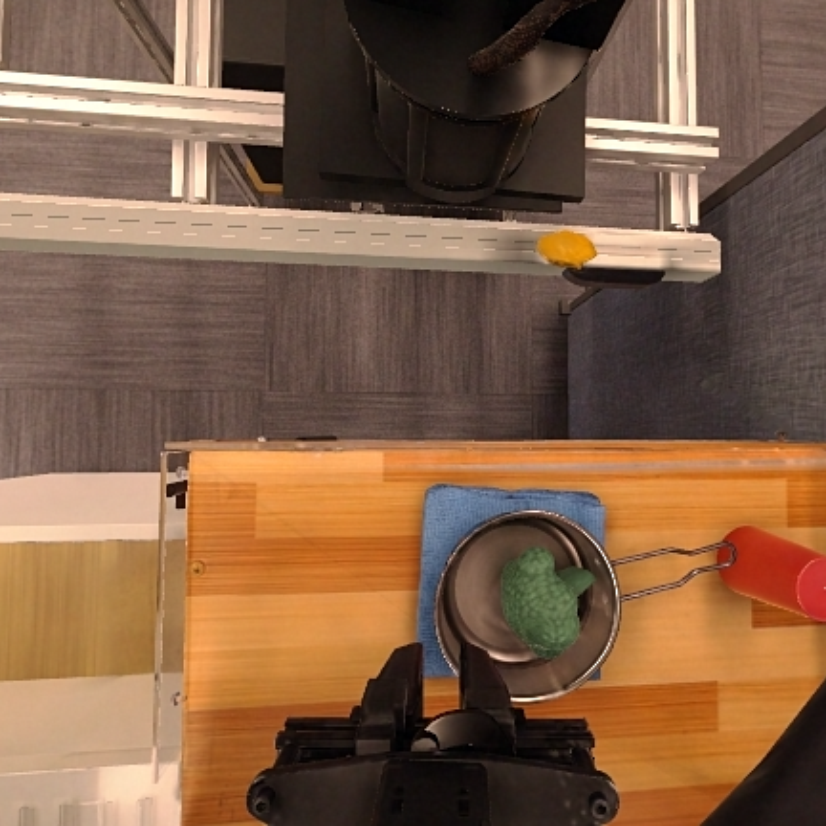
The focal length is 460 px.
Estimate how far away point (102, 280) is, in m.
0.813
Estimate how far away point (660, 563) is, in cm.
27.8
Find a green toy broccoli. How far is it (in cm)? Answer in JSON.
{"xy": [538, 595], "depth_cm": 21.7}
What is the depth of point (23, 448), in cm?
78.9
